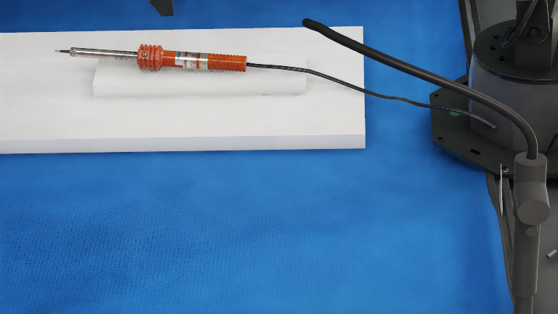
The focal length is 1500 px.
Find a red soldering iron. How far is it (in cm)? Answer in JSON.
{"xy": [176, 59], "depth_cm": 153.5}
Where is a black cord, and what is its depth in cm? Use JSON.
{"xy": [401, 99], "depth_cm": 146.9}
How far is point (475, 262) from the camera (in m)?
1.30
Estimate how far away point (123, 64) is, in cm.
156.4
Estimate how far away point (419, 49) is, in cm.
163.1
